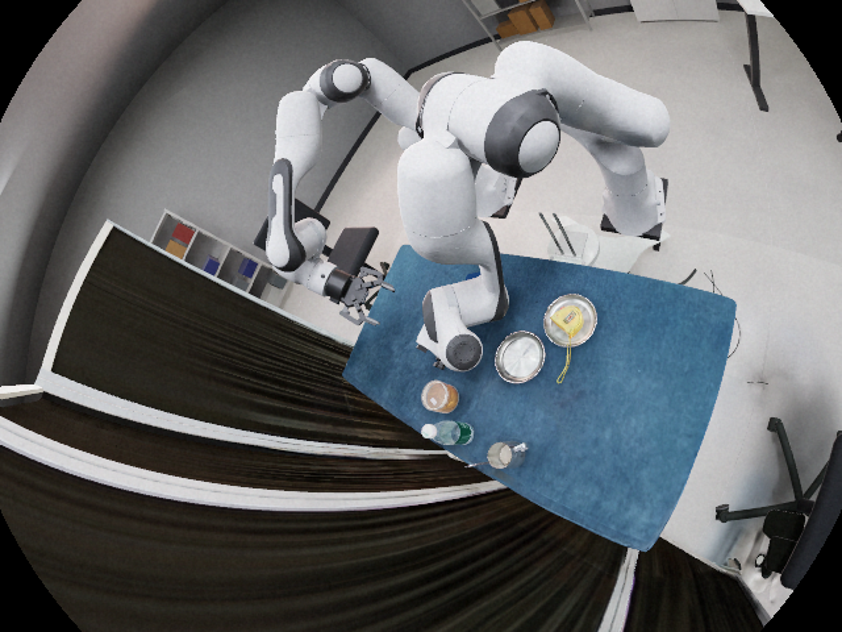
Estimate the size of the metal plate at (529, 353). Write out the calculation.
Physical size: about 13.5 cm
Edge pixels: (519, 331), (519, 383)
Size in pixels = 383 - 331 = 52 px
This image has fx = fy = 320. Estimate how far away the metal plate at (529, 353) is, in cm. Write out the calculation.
Distance = focal length * physical size / size in pixels = 320 * 13.5 / 52 = 83.1 cm
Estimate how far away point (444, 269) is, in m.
1.085
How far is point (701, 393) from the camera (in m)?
0.471
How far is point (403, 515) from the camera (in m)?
0.524
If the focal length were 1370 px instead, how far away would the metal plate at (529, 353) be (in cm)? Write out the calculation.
Distance = focal length * physical size / size in pixels = 1370 * 13.5 / 52 = 355.7 cm
